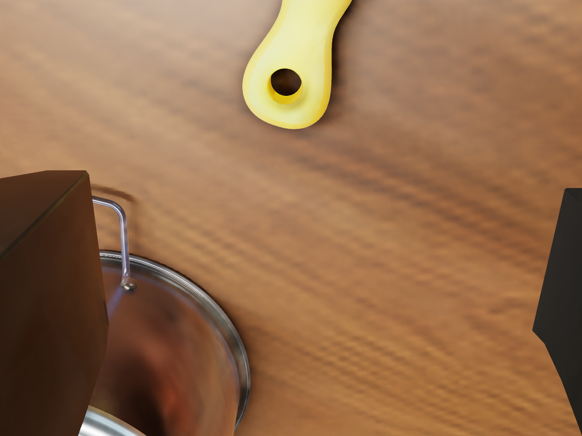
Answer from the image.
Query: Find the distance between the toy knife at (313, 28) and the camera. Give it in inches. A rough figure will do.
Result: 6in
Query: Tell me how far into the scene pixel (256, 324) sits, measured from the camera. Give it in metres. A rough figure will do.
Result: 0.19m
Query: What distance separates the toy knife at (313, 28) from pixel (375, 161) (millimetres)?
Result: 46mm
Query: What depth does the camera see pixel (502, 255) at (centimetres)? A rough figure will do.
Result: 18cm
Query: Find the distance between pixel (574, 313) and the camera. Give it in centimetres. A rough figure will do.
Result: 6cm
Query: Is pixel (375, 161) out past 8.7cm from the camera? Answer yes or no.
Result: Yes
